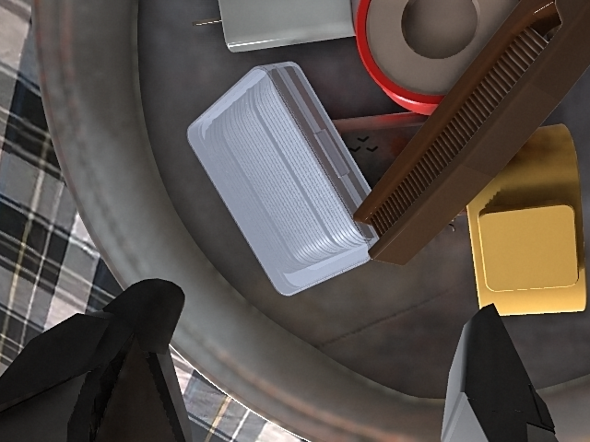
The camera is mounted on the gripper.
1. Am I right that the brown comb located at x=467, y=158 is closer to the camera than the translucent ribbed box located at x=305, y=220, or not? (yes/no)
Yes
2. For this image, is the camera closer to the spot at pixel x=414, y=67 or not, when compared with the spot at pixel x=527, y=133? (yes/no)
No
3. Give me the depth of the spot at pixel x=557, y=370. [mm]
The camera is 205 mm from the spot at pixel x=557, y=370.
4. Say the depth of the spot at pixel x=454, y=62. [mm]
The camera is 157 mm from the spot at pixel x=454, y=62.
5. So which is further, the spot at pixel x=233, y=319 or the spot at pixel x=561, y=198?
I'd go with the spot at pixel x=233, y=319.
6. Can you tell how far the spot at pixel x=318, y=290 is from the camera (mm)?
236 mm from the camera.
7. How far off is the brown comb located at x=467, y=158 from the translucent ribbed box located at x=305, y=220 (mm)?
Approximately 70 mm.
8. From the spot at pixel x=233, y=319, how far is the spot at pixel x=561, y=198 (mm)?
Roughly 138 mm in a straight line.
